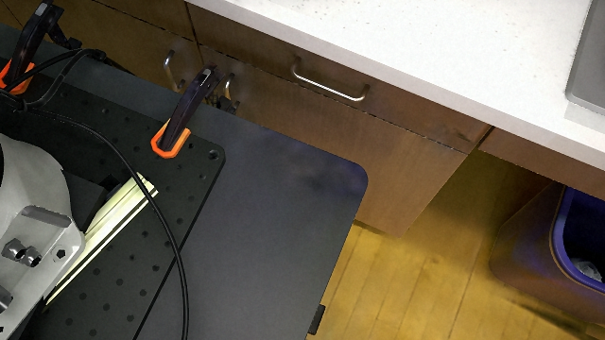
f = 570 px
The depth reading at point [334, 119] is 0.90 meters.
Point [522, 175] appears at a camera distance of 1.51 meters.
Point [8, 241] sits 0.46 meters from the camera.
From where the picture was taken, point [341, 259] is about 1.43 meters away.
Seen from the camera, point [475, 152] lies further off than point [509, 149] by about 0.77 meters.
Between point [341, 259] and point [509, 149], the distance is 0.74 meters.
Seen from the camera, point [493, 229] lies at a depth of 1.46 meters.
